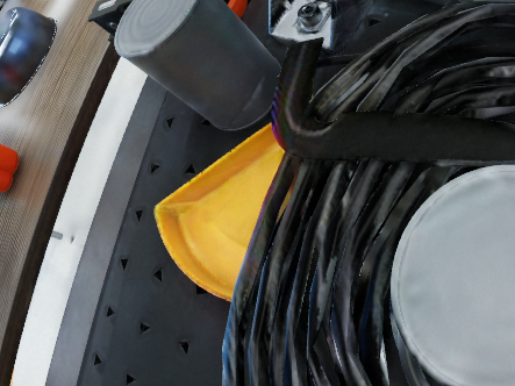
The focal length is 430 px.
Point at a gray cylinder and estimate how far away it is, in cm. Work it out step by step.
Location: (240, 86)
Endpoints: (167, 90), (239, 18)
Size in the image = √((239 - 167)² + (90 - 18)²) = 102 px
True size ≈ 4.0 cm
Depth = focal length · true size / size in the image = 430 · 4.0 / 102 = 16.9 cm
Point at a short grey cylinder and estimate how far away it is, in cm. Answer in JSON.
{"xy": [509, 265], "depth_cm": 6.4}
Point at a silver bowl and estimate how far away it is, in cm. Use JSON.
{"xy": [21, 37], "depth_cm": 37.3}
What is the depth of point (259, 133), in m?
0.160
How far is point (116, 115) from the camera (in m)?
1.552
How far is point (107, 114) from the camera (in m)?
1.593
